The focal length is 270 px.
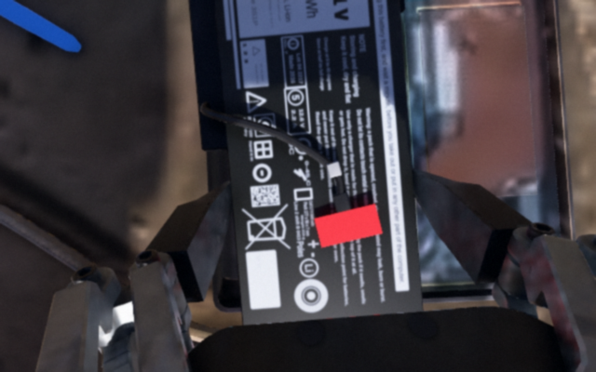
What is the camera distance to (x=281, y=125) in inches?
4.89

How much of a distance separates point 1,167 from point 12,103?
0.044 meters

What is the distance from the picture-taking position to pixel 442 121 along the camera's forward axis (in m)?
0.161

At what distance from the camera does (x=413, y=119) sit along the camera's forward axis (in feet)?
0.537

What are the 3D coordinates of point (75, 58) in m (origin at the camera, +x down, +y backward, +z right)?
(-0.087, -0.183, -0.151)

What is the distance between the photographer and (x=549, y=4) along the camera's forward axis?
0.162 metres

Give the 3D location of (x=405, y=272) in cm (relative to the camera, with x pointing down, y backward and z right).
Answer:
(4.0, -12.5, 5.0)

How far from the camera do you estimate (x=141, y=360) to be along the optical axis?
39mm

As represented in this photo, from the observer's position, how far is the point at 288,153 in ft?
0.408

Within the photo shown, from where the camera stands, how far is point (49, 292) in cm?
18.0

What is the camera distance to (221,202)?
0.108 meters

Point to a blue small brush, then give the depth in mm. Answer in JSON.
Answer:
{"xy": [69, 45], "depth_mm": 178}

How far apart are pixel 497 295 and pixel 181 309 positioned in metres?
0.088

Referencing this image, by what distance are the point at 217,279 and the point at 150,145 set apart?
100 mm

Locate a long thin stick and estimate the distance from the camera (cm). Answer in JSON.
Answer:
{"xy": [69, 253], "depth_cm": 17.1}

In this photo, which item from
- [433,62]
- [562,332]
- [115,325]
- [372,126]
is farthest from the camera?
[433,62]

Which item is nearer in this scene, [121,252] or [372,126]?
[372,126]

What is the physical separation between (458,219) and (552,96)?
14.1 cm

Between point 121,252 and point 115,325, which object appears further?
point 121,252
